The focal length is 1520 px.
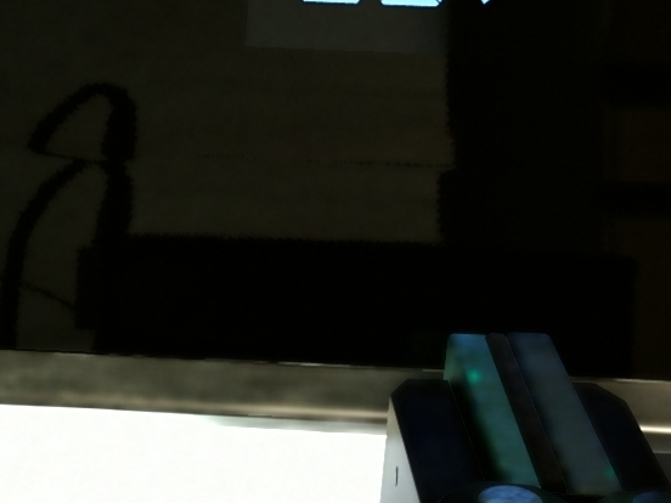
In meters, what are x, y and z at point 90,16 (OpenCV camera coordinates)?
(-0.030, -0.029, 0.187)

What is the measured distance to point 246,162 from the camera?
188mm

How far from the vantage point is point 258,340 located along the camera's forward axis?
18.7 centimetres

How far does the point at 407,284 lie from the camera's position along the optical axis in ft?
0.617

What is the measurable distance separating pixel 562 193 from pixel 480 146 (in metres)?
0.011

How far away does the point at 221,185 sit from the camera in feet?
0.615

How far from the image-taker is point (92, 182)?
18.7cm

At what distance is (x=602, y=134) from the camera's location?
0.190 m

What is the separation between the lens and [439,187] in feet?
0.619

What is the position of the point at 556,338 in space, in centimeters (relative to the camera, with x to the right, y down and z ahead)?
(2.7, 1.1, 18.9)

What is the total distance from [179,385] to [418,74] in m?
0.048

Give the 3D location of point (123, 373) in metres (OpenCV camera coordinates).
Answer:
(-0.026, 0.015, 0.186)

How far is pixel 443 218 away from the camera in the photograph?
0.189 meters

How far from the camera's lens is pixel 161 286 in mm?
187
